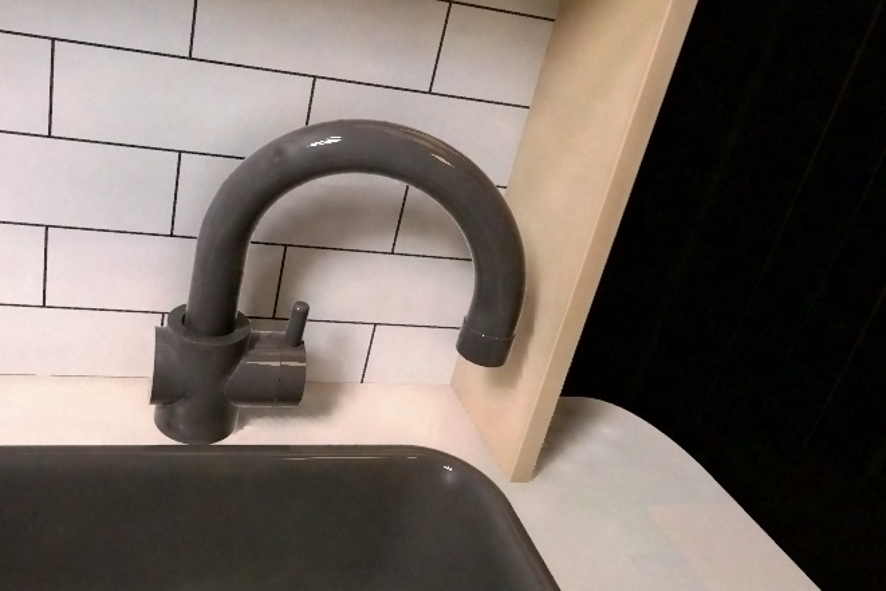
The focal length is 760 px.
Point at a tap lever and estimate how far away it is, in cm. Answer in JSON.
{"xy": [288, 398], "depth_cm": 31.1}
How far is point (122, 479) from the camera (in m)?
0.289
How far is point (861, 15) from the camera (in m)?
1.115
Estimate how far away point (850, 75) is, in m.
1.179
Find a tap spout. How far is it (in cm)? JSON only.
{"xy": [235, 211], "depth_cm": 27.5}
